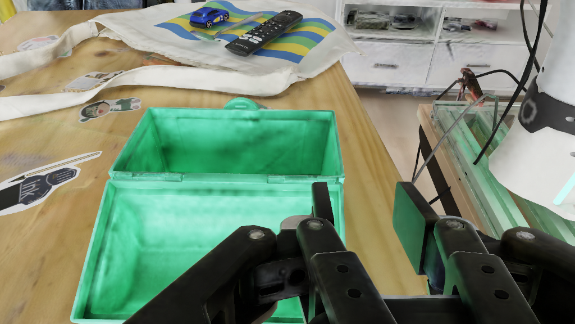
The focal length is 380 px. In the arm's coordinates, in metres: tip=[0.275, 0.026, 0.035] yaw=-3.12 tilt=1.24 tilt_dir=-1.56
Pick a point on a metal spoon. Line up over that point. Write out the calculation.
Metal spoon: pixel (199, 34)
Where the gripper would land: (340, 310)
Offset right in the image ≈ -0.157 m
Offset up in the image ≈ 0.394 m
Image right, in the arm's axes = (cos(yaw), sin(yaw)) = (cos(-3.12), sin(-3.12)) = (-1.000, -0.022)
Image up, in the arm's axes = (-sin(yaw), cos(yaw)) = (0.022, -1.000)
Move = offset right × image right + offset up × image up = -0.157 × (-1.000, -0.022) + 0.394 × (0.022, -1.000) = (0.166, -0.391) m
New position = tip + move = (0.275, 0.026) + (0.166, -0.391) = (0.441, -0.365) m
Distance to move = √(0.166² + (-0.391)²) = 0.425 m
Lined up to begin with (within 0.02 m)? 0.425 ≥ 0.02, so no
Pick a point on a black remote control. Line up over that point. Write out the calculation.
Black remote control: pixel (268, 34)
Where the gripper would land: (340, 310)
Offset right in the image ≈ -0.062 m
Offset up in the image ≈ 0.392 m
Image right, in the arm's axes = (cos(yaw), sin(yaw)) = (cos(-3.12), sin(-3.12)) = (-1.000, -0.022)
Image up, in the arm's axes = (-sin(yaw), cos(yaw)) = (0.022, -1.000)
Move = offset right × image right + offset up × image up = -0.062 × (-1.000, -0.022) + 0.392 × (0.022, -1.000) = (0.071, -0.391) m
New position = tip + move = (0.275, 0.026) + (0.071, -0.391) = (0.346, -0.365) m
Distance to move = √(0.071² + (-0.391)²) = 0.397 m
Lined up to begin with (within 0.02 m)? 0.397 ≥ 0.02, so no
